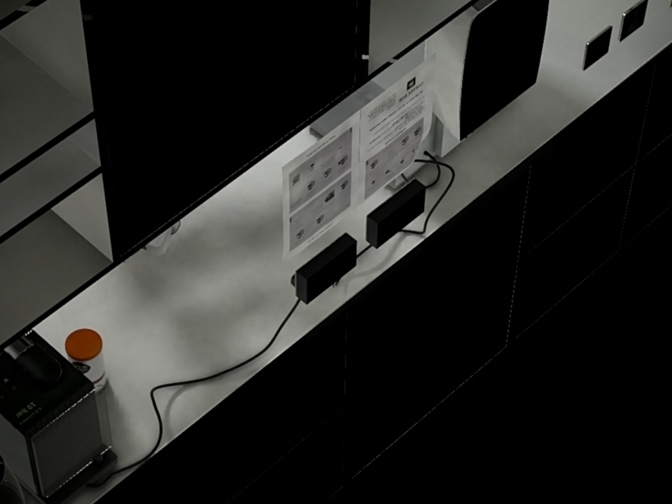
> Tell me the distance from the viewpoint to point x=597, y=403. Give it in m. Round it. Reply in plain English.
Around 5.2 m.
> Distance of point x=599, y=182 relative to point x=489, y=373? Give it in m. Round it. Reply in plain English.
approx 0.6 m
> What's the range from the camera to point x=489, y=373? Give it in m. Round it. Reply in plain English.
Looks like 5.2 m.
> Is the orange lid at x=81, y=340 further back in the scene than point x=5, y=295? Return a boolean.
true
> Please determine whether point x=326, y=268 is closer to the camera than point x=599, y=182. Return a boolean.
true
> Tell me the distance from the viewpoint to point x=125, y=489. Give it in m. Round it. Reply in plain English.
It's 4.0 m away.
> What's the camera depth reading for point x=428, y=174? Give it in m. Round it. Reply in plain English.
Point x=428, y=174 sits about 4.5 m away.
